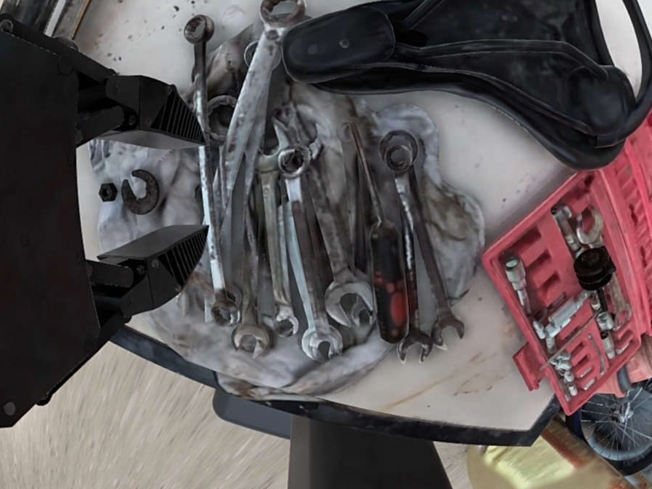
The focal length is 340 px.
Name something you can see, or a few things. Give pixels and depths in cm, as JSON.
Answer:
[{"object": "large silver combination wrench", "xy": [233, 157], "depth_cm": 19.6}, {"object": "black saddle", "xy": [562, 90], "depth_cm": 17.9}, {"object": "yellowish flat slab", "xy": [562, 488], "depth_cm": 69.7}, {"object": "open end wrench", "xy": [332, 235], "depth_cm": 22.1}]

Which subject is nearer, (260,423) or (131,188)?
(131,188)

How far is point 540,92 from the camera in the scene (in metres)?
0.18

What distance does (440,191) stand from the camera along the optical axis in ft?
0.71

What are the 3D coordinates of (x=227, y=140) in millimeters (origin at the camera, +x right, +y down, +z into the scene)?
(-61, -64, 194)

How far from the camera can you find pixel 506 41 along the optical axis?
0.13 meters

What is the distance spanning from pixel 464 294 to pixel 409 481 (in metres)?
0.24

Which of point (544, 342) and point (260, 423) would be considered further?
point (260, 423)

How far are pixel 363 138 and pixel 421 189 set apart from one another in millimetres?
54

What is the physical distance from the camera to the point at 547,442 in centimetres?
84.0

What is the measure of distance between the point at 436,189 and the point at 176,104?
16.9 cm

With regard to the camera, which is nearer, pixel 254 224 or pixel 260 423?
pixel 254 224

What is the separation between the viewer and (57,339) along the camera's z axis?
59 millimetres

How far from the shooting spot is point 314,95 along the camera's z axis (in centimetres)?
20.0

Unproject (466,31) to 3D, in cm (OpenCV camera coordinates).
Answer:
(9.2, -13.7, 17.4)

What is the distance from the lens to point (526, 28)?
0.559 feet

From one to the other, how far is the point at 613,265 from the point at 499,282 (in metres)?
0.10

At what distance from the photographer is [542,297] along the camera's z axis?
0.756 feet
